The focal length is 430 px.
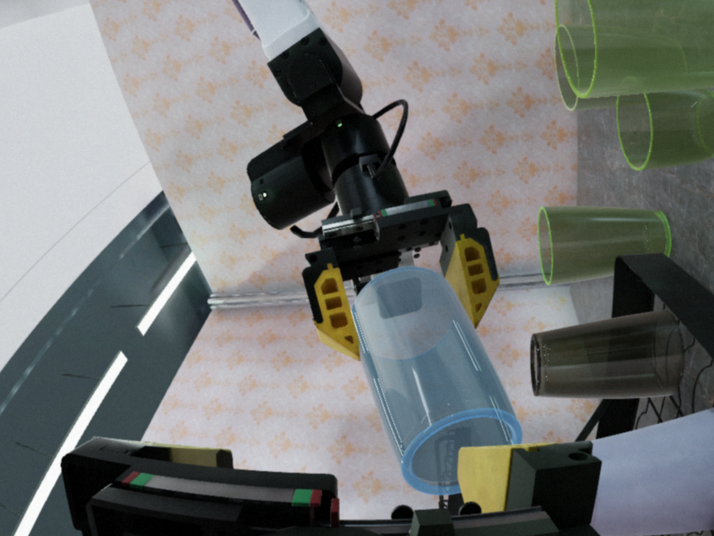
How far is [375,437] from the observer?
29.14 inches

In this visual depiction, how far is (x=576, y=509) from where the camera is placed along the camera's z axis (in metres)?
0.093

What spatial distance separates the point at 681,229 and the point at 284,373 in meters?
0.796

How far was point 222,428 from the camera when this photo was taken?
82.4 cm

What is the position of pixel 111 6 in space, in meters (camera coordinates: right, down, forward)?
(-0.530, -0.567, 0.716)

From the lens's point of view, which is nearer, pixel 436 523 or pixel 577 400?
pixel 436 523

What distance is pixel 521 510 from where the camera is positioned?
79 mm

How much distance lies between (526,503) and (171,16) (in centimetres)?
94.8

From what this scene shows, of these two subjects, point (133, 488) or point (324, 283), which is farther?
point (324, 283)

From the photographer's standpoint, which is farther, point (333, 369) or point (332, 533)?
point (333, 369)

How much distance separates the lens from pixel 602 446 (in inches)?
8.31

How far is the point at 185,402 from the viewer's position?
90.2 cm

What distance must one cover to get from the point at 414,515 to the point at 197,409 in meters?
0.922

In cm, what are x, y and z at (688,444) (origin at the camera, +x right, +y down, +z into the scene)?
(18.9, 9.9, 18.2)

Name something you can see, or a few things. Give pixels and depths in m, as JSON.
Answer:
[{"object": "green clear cup", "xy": [673, 28], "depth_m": 0.163}, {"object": "blue clear cup", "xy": [426, 433], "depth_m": 0.184}, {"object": "black wire dish rack", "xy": [706, 314], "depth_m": 0.232}, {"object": "grey clear cup", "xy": [580, 363], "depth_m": 0.335}]

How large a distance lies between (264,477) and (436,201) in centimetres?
25.1

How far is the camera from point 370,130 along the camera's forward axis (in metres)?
0.353

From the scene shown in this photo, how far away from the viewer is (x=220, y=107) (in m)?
0.840
